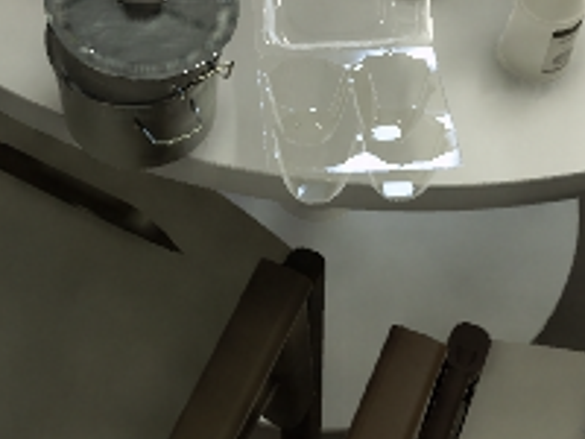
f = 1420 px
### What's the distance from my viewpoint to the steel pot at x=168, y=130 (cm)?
76.7

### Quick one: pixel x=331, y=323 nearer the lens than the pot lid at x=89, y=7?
no

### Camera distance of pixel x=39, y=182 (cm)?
115.7

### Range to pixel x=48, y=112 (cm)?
81.6

